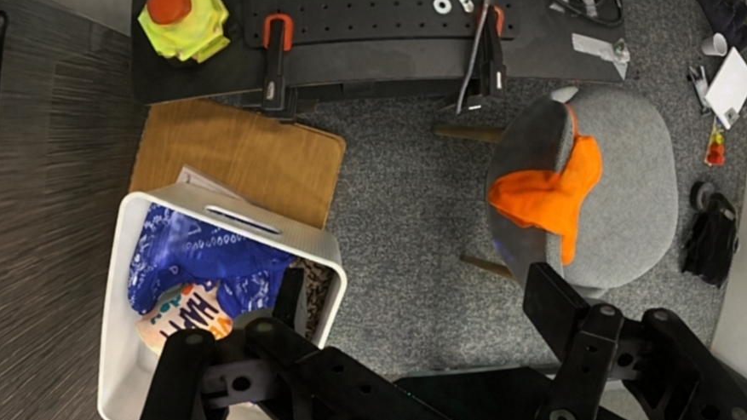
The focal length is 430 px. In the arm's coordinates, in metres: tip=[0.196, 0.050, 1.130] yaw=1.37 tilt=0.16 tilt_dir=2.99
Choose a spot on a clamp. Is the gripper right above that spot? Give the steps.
Clamp: at (280, 104)
Spot straight below the gripper: (351, 160)
Error right in the picture ≈ -0.089 m
Error up in the picture ≈ 0.092 m
Picture right, in the arm's axes = (cos(yaw), sin(yaw)) = (cos(1.37), sin(1.37)) = (0.199, 0.980)
Picture up, in the arm's axes = (-sin(yaw), cos(yaw)) = (-0.980, 0.199)
Move = error right × picture right + error up × picture up = -0.089 × (0.199, 0.980) + 0.092 × (-0.980, 0.199) = (-0.108, -0.069) m
Goal = tip + move = (0.196, 0.050) + (-0.108, -0.069) = (0.088, -0.019) m
Distance to move = √((-0.108)² + (-0.069)²) = 0.128 m
Lined up (within 0.02 m)? 0.128 ≥ 0.02, so no
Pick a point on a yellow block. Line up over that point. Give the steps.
Yellow block: at (174, 21)
Spot straight below the gripper: (351, 160)
Error right in the picture ≈ -0.182 m
Error up in the picture ≈ 0.172 m
Picture right, in the arm's axes = (cos(yaw), sin(yaw)) = (cos(1.37), sin(1.37)) = (0.199, 0.980)
Picture up, in the arm's axes = (-sin(yaw), cos(yaw)) = (-0.980, 0.199)
Move = error right × picture right + error up × picture up = -0.182 × (0.199, 0.980) + 0.172 × (-0.980, 0.199) = (-0.205, -0.144) m
Goal = tip + move = (0.196, 0.050) + (-0.205, -0.144) = (-0.009, -0.094) m
Distance to move = √((-0.205)² + (-0.144)²) = 0.251 m
Lined up before moving (within 0.02 m)? 0.251 ≥ 0.02, so no
